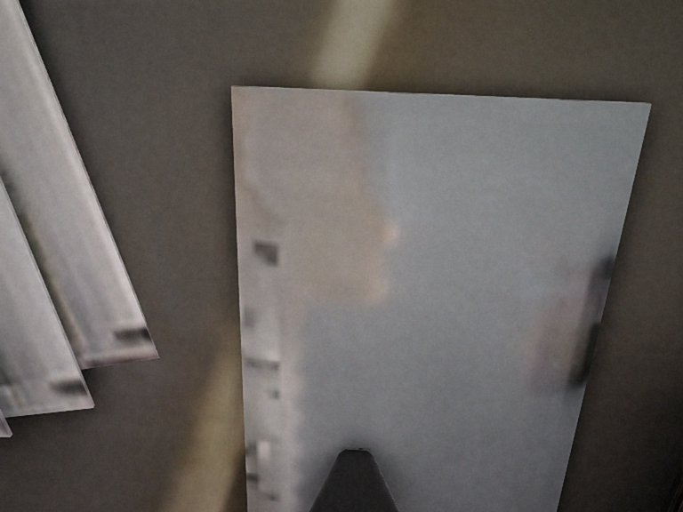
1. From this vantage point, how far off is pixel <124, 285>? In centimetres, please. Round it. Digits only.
10
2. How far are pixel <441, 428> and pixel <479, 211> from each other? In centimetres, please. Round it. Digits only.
3
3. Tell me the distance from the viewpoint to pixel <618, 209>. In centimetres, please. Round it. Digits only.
9
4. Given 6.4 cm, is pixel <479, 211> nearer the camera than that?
No.
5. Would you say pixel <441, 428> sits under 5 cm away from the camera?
No.
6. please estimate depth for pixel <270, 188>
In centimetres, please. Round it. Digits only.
9
